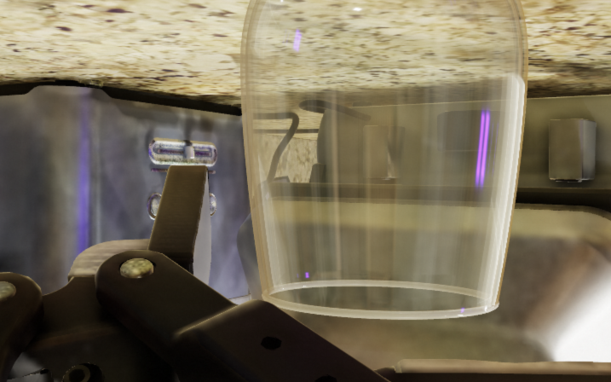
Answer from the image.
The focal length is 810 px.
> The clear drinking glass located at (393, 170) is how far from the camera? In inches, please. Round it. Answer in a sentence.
It's roughly 8 inches from the lens.
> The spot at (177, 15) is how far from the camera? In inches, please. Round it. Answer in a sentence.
It's roughly 14 inches from the lens.
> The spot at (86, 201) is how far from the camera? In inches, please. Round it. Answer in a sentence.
It's roughly 22 inches from the lens.
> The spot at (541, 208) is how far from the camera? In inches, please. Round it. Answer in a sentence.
It's roughly 19 inches from the lens.
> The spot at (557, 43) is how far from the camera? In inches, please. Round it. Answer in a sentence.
It's roughly 16 inches from the lens.
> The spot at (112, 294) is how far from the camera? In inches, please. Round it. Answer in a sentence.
It's roughly 4 inches from the lens.
